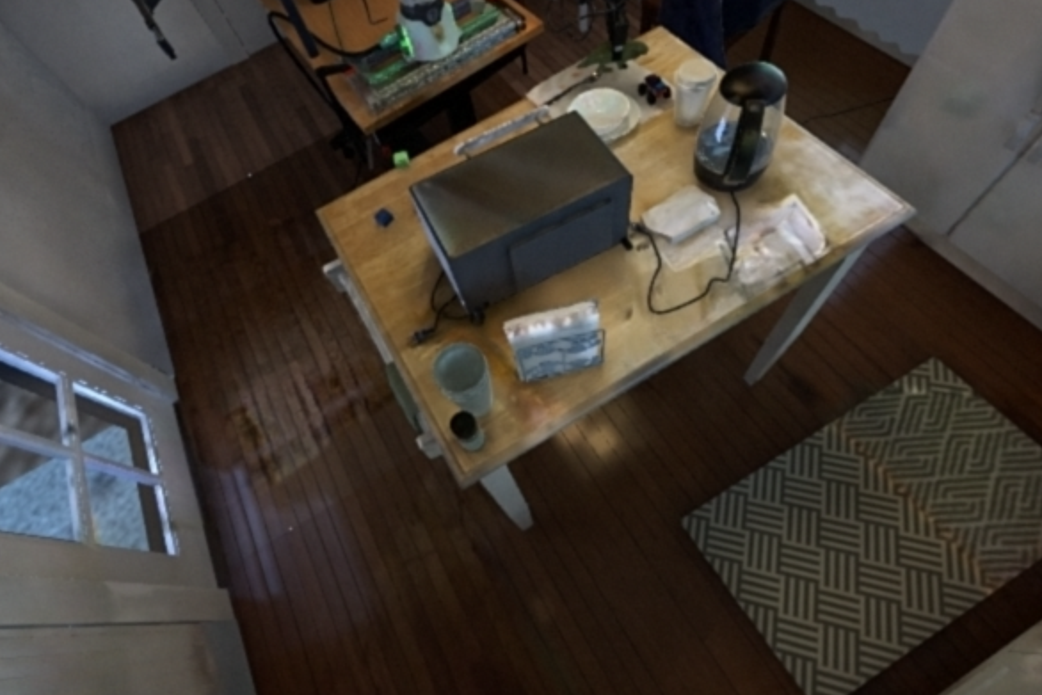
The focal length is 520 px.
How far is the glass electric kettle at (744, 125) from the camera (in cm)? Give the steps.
True span ~ 14.5 cm
Opposite edges: (704, 112), (778, 137)
Span in pixels = sqrt((778 - 704)**2 + (137 - 112)**2) = 78 px
Distance = focal length * true span / span in pixels = 520 * 14.5 / 78 = 96.7 cm
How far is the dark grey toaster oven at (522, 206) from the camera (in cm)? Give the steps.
True span ~ 36.3 cm
Opposite edges: (434, 249), (620, 160)
Span in pixels = sqrt((620 - 434)**2 + (249 - 160)**2) = 206 px
Distance = focal length * true span / span in pixels = 520 * 36.3 / 206 = 91.6 cm
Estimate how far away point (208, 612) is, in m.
1.653
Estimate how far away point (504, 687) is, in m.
1.547
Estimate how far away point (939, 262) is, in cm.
190.8
